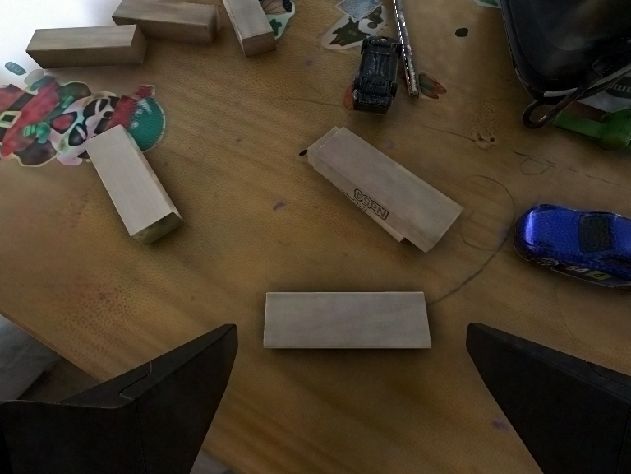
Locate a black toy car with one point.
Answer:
[379,88]

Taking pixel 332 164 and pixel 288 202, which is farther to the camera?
pixel 288 202

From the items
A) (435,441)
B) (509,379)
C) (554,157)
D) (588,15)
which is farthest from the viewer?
(554,157)

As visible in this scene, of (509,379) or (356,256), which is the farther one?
(356,256)

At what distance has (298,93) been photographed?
0.662 feet

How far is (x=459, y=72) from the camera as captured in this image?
207 millimetres

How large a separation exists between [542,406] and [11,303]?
0.233m

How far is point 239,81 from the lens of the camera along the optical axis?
207 millimetres

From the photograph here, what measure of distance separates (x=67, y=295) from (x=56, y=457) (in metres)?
0.145

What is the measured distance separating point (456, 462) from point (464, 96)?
0.702 ft

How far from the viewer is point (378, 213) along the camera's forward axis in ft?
0.476

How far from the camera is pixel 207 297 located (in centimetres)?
15.0

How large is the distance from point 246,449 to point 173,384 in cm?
8.2

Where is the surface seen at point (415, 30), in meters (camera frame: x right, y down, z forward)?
(0.079, -0.163, 0.224)

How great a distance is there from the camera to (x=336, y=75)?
20.8cm

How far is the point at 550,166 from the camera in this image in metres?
0.176

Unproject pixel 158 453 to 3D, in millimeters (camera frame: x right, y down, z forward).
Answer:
(-35, 48, 62)

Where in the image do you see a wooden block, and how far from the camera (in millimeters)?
[283, 313], 132 millimeters

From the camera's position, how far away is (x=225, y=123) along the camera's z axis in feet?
0.632
